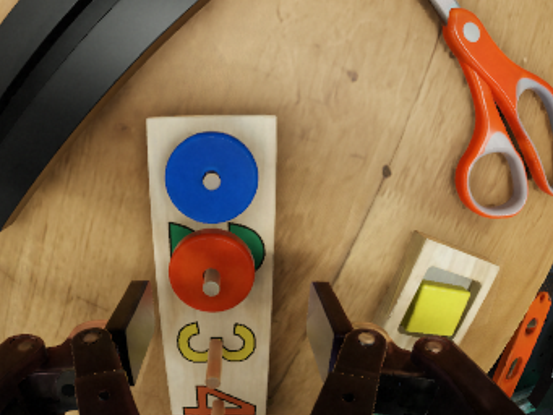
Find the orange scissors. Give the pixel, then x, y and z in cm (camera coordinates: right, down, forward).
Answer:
(477, 65), at (9.5, -6.8, 15.9)

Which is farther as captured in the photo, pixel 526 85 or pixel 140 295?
pixel 526 85

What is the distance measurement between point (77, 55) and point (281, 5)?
0.290ft

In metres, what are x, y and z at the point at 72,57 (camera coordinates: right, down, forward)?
(-0.081, -0.064, 0.136)

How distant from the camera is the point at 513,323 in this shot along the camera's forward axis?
0.704 feet

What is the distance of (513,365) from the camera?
356 mm

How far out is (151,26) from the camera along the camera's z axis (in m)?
0.138

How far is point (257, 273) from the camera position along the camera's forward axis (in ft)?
0.562

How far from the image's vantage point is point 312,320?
0.134m

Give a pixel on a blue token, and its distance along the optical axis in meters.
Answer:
[234,162], 0.148 meters

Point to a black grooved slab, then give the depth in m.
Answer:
(81, 13), 0.140 m

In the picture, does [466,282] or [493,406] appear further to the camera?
[466,282]

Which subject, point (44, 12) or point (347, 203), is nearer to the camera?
point (44, 12)

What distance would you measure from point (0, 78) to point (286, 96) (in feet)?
0.415

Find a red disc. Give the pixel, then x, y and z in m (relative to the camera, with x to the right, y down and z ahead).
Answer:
(210, 253), at (-0.027, 0.019, 0.156)

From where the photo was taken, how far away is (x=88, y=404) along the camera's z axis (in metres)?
0.061

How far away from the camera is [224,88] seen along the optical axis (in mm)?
162

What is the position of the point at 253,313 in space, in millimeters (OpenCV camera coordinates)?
(-10, 50, 176)

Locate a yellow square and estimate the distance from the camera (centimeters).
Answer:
(443, 318), 18.8 centimeters

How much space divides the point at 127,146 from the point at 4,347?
0.106m

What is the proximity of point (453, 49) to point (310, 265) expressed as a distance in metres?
0.126

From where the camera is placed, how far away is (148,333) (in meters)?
0.127
